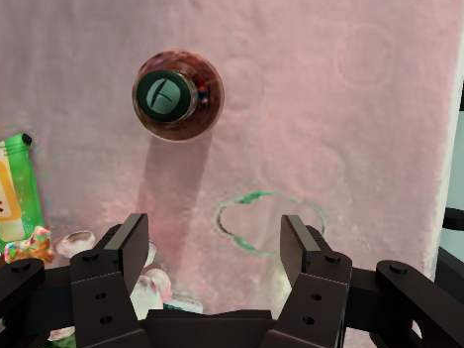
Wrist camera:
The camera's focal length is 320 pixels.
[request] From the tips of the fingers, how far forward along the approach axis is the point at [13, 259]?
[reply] 18.1 centimeters
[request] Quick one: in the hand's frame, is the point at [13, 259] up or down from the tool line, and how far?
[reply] down: 11.1 centimeters
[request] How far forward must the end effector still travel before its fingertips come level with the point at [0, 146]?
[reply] 21.7 centimeters
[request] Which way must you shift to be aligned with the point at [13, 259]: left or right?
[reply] left
